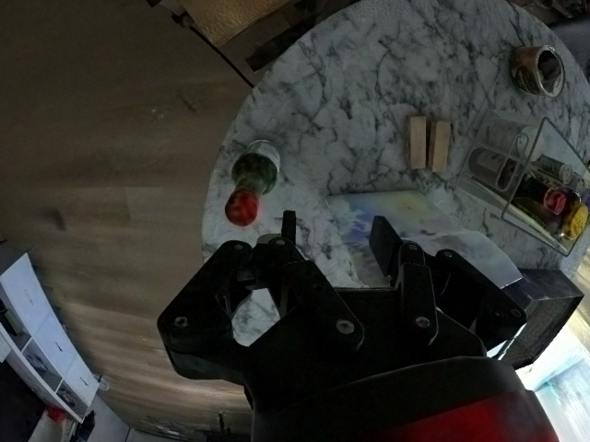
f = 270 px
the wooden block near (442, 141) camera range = 34 centimetres
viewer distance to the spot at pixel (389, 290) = 10 centimetres
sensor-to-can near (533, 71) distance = 24 centimetres
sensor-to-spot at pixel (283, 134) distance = 35 centimetres
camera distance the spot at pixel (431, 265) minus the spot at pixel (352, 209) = -22 centimetres
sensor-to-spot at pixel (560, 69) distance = 23 centimetres
